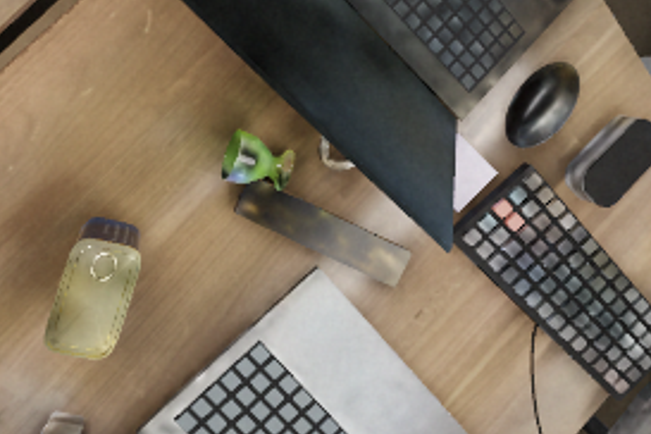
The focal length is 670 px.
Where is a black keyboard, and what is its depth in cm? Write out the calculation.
Location: (614, 325)
Opposite edges: (530, 319), (602, 248)
Size in pixels = √((602 - 530)² + (319 - 248)²) = 101 px
Real size ≈ 11.9 cm
Distance = focal length × real size / size in pixels = 670 × 11.9 / 101 = 78.9 cm
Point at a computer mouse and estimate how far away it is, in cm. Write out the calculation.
Location: (547, 87)
Opposite edges: (507, 138), (577, 69)
Size in pixels = √((577 - 507)² + (138 - 69)²) = 98 px
Real size ≈ 11.0 cm
Distance = focal length × real size / size in pixels = 670 × 11.0 / 98 = 75.2 cm
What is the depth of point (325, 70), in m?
0.55
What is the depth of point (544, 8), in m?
0.74
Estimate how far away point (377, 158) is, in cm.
53.0
